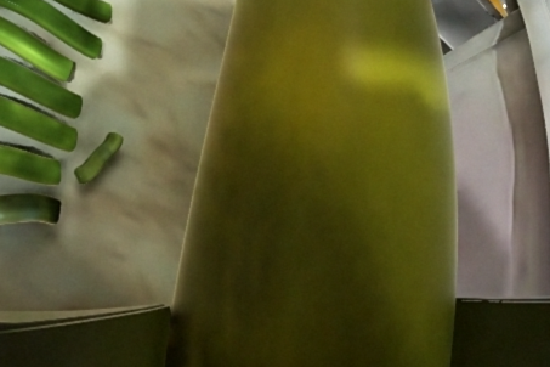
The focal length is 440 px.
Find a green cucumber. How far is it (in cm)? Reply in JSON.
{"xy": [342, 162], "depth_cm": 7.8}
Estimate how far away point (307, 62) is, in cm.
8.7
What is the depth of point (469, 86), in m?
0.224
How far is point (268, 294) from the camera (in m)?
0.072
